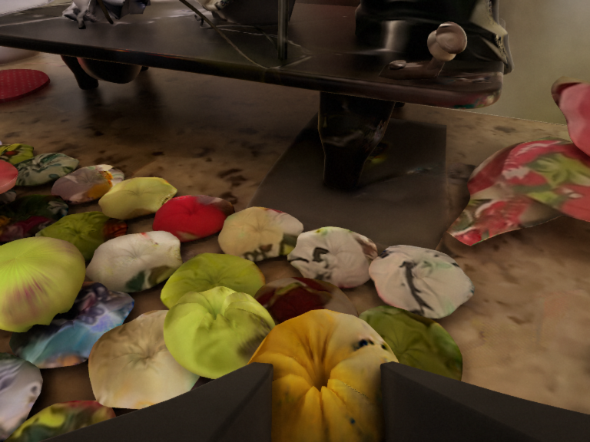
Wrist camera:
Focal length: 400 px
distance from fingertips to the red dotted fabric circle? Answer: about 0.415 meters
